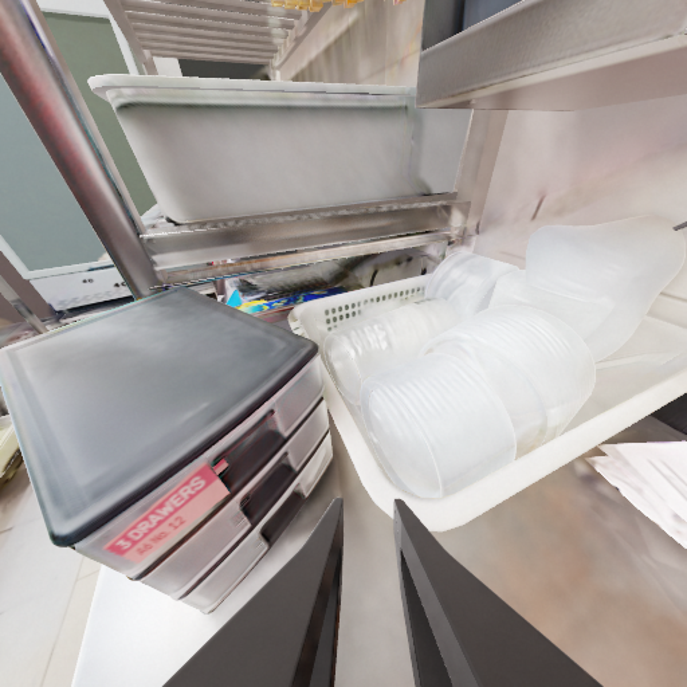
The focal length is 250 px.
Prompt: Ranking the grey plastic tub at 181,148 and the stacked drawer box at 209,463 by distance from the camera, which comes out farther? Reply in plain English.
Response: My answer is the grey plastic tub.

Prompt: I want to know how far the grey plastic tub at 181,148 is from the stacked drawer box at 209,463. Reply in plain English.
Response: 12.3in or so.

Prompt: Checking: how far is the surface at 408,502 from my camera right now? Reply in plain English.
Response: Around 5.9in.

